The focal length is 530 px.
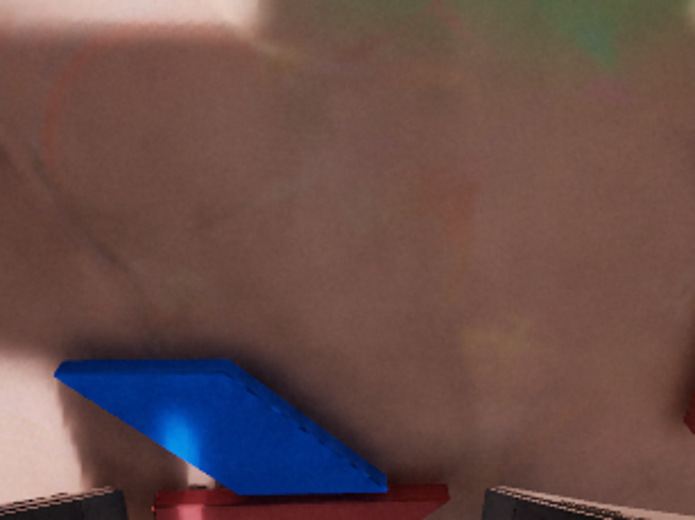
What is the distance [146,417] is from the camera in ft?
0.316

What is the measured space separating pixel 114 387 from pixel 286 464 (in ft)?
0.116

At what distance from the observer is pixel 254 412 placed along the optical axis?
0.318 ft

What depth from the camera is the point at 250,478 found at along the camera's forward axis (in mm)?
104

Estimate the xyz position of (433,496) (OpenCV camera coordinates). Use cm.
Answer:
(1.7, 4.8, 11.0)

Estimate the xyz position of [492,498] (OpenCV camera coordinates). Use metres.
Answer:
(0.028, 0.046, 0.104)

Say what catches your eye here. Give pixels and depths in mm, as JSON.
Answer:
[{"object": "blue parallelogram tile", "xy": [166, 392], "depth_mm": 94}]

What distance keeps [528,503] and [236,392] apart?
5.1 centimetres

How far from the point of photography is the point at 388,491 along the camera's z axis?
111 mm

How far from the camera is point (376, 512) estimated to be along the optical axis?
11.0 centimetres

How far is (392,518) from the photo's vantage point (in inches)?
4.38

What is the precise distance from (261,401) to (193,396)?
12 millimetres

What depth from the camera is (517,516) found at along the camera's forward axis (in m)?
0.090

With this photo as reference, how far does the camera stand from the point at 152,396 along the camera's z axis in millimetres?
94
